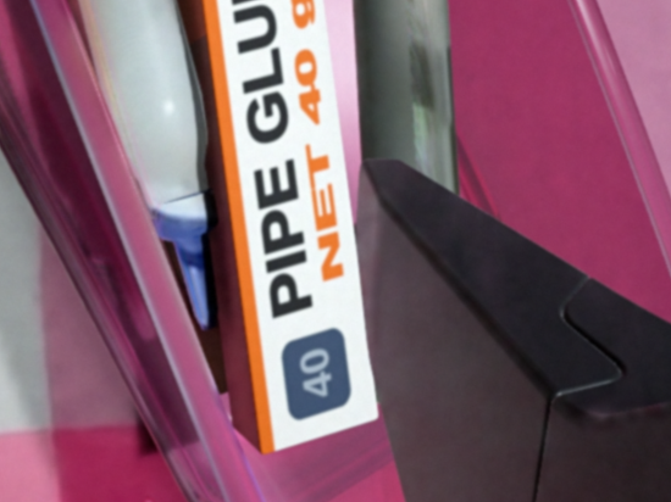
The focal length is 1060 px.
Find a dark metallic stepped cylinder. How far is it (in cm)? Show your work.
Location: (384, 60)
Edge pixels: (356, 86), (452, 80)
Size in pixels = √((452 - 356)² + (86 - 80)²) = 96 px
True size ≈ 2.1 cm
Depth = focal length × true size / size in pixels = 1060 × 2.1 / 96 = 23.2 cm
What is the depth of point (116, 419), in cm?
26.9
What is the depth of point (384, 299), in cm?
9.6
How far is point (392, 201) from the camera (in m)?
0.095
